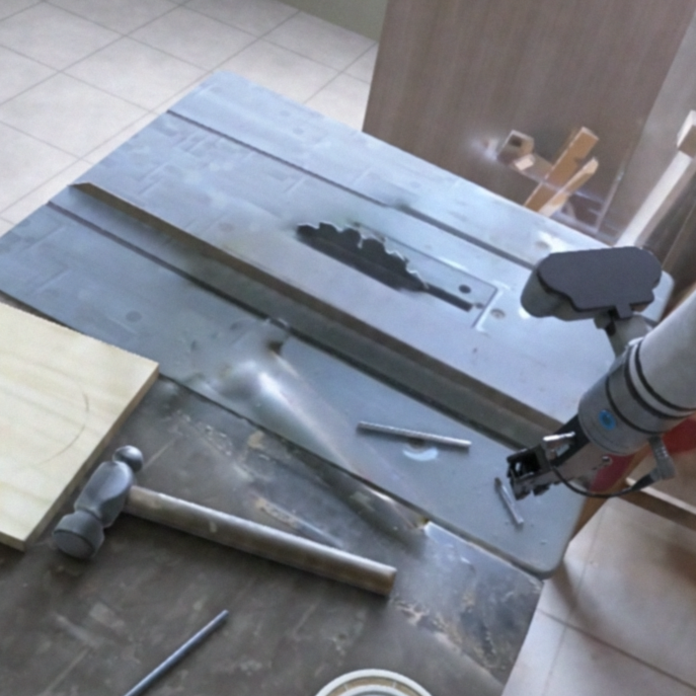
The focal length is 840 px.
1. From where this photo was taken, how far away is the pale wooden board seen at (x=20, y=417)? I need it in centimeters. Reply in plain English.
From the lens, the pale wooden board seen at (x=20, y=417) is about 72.1 centimeters away.
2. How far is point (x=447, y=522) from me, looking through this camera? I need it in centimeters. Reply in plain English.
Measured from the camera, point (x=447, y=522) is 73.3 centimeters away.
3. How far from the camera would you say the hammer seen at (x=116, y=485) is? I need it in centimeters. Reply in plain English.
The camera is separated from the hammer seen at (x=116, y=485) by 67.1 centimeters.
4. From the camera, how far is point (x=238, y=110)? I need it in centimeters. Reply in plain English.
Along the camera's viewing axis, point (x=238, y=110) is 114.0 centimeters out.
